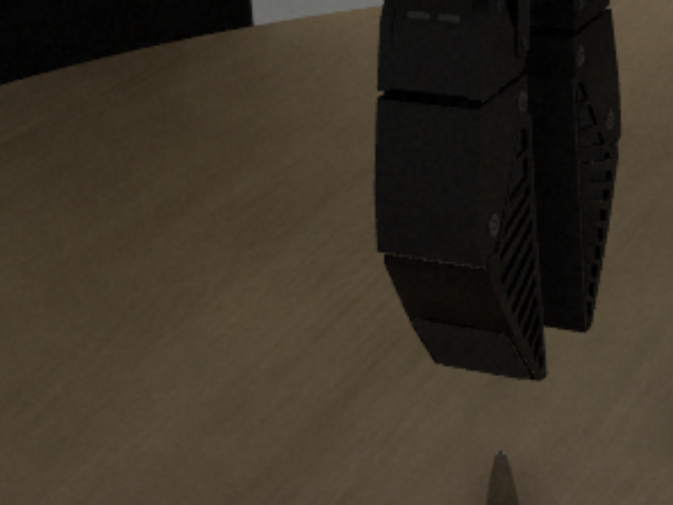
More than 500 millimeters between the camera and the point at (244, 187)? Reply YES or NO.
YES
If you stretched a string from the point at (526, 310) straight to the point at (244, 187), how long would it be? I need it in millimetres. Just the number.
289
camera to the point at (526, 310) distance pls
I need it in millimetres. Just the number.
418
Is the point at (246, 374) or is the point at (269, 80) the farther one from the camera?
point at (269, 80)
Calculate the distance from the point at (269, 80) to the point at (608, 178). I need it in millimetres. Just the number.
361
